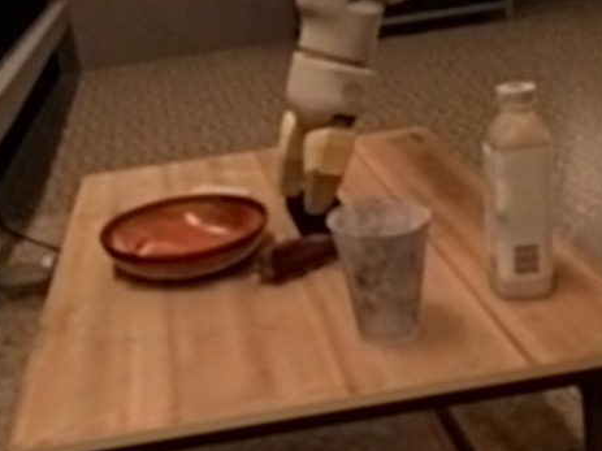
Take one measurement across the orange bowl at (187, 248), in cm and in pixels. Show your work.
Physical size: about 19.4 cm
Edges: (104, 249), (267, 222)
Apparent size = sqrt((267 - 104)^2 + (249 - 222)^2) = 165 px
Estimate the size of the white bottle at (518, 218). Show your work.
Physical size: about 19.1 cm
Edges: (518, 108), (518, 300)
Apparent size = 300 - 108 = 192 px
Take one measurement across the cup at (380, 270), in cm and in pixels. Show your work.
Physical size: about 14.2 cm
Edges: (380, 197), (380, 345)
Apparent size = 345 - 197 = 148 px
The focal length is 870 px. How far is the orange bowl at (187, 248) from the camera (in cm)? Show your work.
Depth = focal length * physical size / apparent size = 870 * 19.4 / 165 = 102.3 cm
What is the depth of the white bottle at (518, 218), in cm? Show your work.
Depth = focal length * physical size / apparent size = 870 * 19.1 / 192 = 86.5 cm
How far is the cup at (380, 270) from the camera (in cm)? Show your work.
Depth = focal length * physical size / apparent size = 870 * 14.2 / 148 = 83.5 cm
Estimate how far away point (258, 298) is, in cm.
95.2
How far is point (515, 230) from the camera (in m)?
0.842
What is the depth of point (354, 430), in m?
1.474
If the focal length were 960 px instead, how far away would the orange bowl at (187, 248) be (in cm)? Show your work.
Depth = focal length * physical size / apparent size = 960 * 19.4 / 165 = 112.9 cm
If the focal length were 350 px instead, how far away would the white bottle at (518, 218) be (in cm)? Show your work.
Depth = focal length * physical size / apparent size = 350 * 19.1 / 192 = 34.8 cm
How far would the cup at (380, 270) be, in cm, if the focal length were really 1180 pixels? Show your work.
Depth = focal length * physical size / apparent size = 1180 * 14.2 / 148 = 113.2 cm
